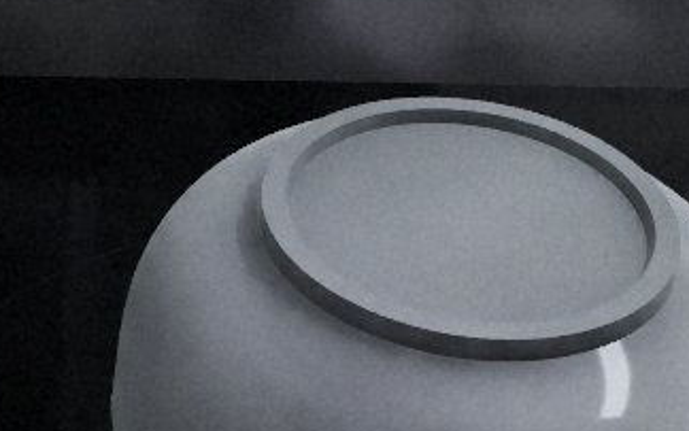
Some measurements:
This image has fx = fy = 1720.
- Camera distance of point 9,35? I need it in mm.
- 515mm
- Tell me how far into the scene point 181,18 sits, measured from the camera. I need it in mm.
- 534mm
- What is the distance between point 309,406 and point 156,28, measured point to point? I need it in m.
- 0.282m
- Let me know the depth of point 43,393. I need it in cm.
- 37.7cm
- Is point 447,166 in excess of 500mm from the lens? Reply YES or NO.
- NO
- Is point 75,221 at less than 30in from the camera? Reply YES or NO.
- YES
